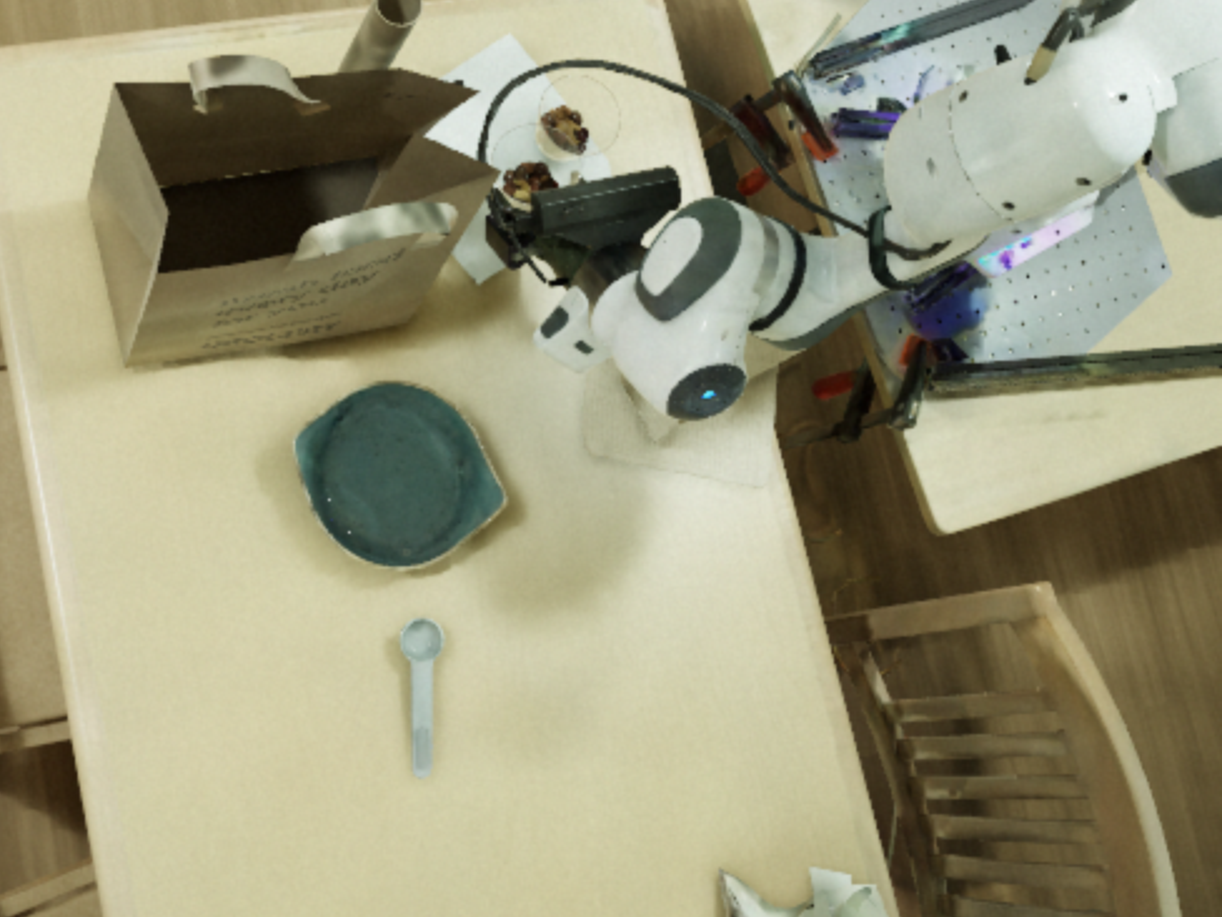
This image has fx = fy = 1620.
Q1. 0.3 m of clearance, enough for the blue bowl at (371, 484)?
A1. yes

